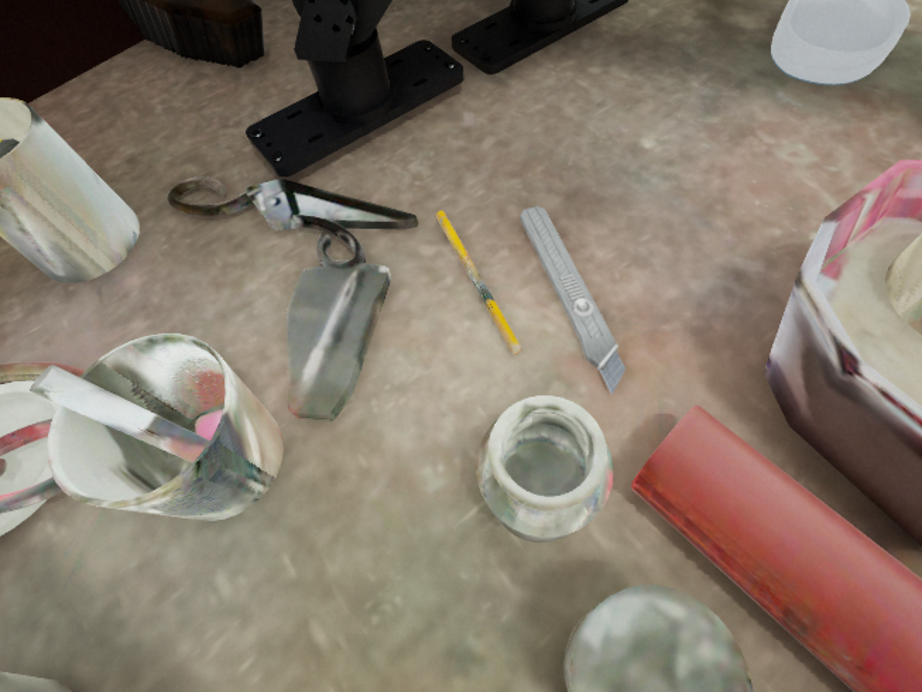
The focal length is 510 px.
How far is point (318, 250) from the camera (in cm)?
38.4
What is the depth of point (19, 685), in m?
0.231
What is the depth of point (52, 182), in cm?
34.8
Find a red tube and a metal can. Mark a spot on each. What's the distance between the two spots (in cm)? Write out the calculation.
Red tube: pixel (819, 550), depth: about 22.6 cm
Metal can: pixel (85, 225), depth: about 37.5 cm
Gap across the image: about 47.3 cm
Depth gap = 37.5 - 22.6 = 14.9 cm
Straight-line distance = sqrt(gap across the image^2 + depth gap^2) = sqrt(47.3^2 + 14.9^2) = 49.6 cm
